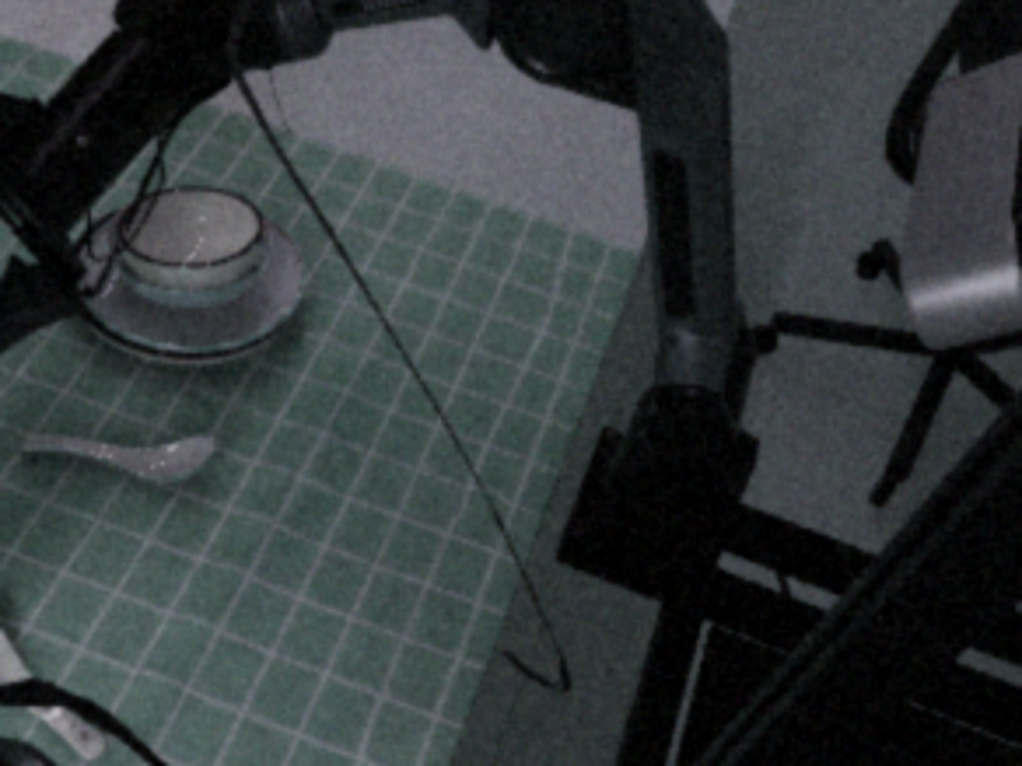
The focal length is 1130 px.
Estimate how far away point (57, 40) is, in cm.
109.9
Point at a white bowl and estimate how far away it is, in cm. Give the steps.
Position in the image: (183, 222)
Opposite edges: (115, 237), (266, 237)
Span in pixels = 266 - 115 = 151 px
True span: about 11.3 cm
Distance = focal length * true span / span in pixels = 1130 * 11.3 / 151 = 84.6 cm
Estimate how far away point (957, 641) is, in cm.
35.1
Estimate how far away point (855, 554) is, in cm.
89.4
